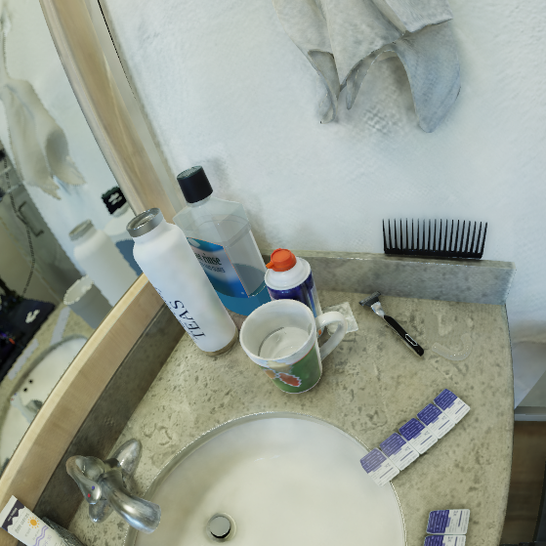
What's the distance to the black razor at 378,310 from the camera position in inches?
About 17.6 inches from the camera.
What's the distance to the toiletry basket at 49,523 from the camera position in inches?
About 9.2 inches from the camera.
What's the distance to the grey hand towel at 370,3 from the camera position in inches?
About 6.4 inches from the camera.
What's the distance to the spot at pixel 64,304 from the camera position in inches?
About 13.6 inches from the camera.
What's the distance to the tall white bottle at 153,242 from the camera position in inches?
About 13.7 inches from the camera.
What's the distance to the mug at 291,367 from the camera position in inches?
About 13.0 inches from the camera.
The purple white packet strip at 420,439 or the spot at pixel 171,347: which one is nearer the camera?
That's the purple white packet strip at 420,439.
